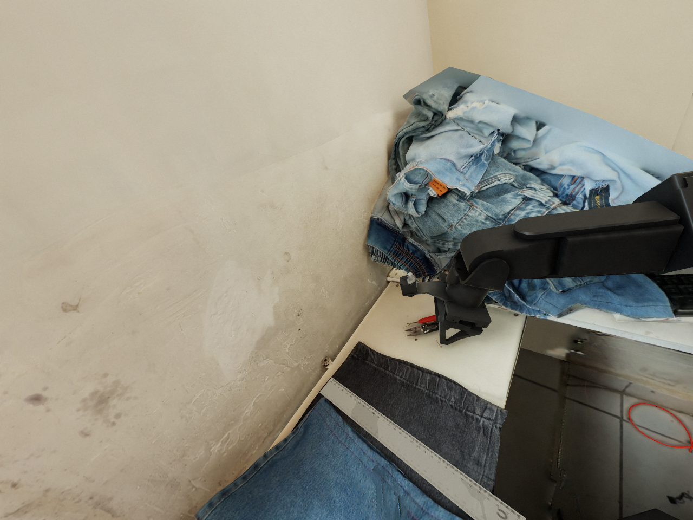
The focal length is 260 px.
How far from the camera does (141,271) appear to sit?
10.86 inches

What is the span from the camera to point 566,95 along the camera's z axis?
616 mm

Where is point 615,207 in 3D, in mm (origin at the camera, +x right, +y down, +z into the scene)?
(329, -64, 315)

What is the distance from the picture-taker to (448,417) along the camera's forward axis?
0.381 meters

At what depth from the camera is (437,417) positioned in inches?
15.16

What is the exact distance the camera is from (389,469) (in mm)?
347

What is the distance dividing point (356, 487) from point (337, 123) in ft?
1.857

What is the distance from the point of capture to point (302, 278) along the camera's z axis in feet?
1.504

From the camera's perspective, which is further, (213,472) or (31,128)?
(213,472)

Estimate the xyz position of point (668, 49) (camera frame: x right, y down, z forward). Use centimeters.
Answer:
(62.6, -41.0, 50.0)

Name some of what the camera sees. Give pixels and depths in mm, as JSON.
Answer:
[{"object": "black denim trousers", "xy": [420, 398], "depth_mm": 413}, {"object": "clear plastic ruler", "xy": [424, 463], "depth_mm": 345}]

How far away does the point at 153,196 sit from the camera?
0.274 meters

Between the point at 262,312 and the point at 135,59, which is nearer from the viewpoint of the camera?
the point at 135,59

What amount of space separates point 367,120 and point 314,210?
0.239m

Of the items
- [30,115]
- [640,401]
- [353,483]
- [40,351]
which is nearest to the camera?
[30,115]

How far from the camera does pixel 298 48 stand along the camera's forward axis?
383 millimetres

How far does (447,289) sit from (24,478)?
513 mm

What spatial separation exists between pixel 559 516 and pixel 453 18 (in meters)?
1.399
